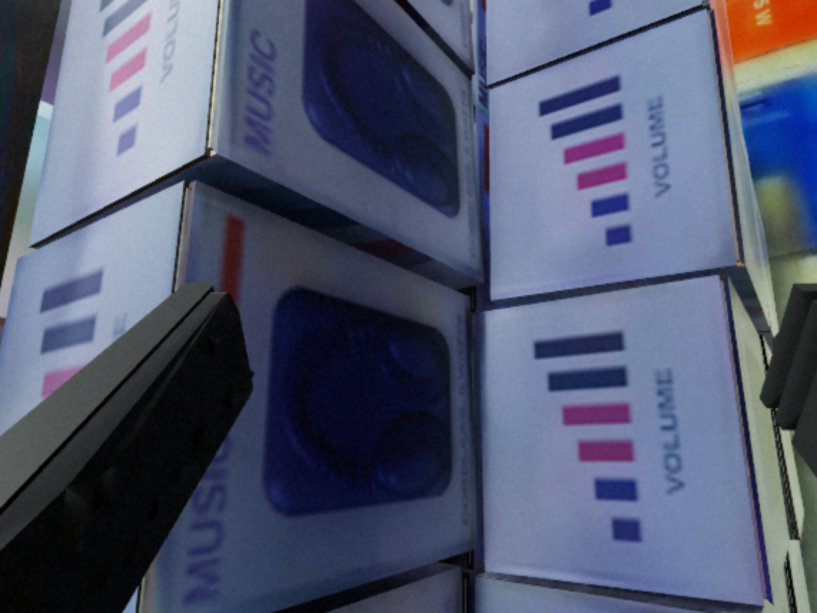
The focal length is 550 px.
Is the stacked box at column 661, row 446 still farther away than 4cm along the line the tool tip is pointing? (Y/N) -> Y.
Is the separation between the point at column 359, row 350 and the tool tip below 4cm? (Y/N) -> N.
Forward distance along the gripper's pointing direction, fingertips to the point at column 515, row 499 (cm)? Roughly is fine. -> 8
Where is the stacked box at column 661, row 446 vertically relative to where my hand is pointing, in the wrist camera image (cm)? Roughly is fine. Use signs: + is up. -> -9
Looking at this wrist-camera photo, should the end effector go up or down to be pointed right at the point at column 515, row 499? -> down
The stacked box at column 661, row 446 sits on which side of the fingers, left or right? -> right
Is the point at column 515, row 499 on the left or right of the gripper as seen in the photo? -> right
